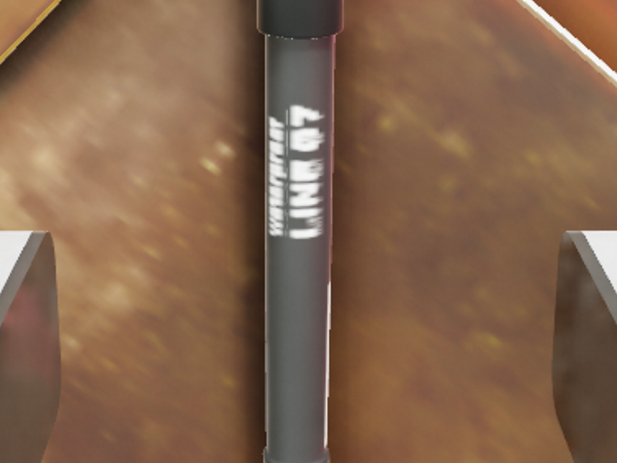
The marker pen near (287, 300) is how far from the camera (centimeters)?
22.6 centimeters
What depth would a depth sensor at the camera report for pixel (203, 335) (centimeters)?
24.1 centimeters
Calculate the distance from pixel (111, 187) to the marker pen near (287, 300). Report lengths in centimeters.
3.4 centimeters
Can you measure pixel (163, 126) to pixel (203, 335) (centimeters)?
3.7 centimeters
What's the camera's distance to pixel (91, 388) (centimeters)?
24.4 centimeters
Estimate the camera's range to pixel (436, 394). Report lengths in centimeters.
24.6 centimeters
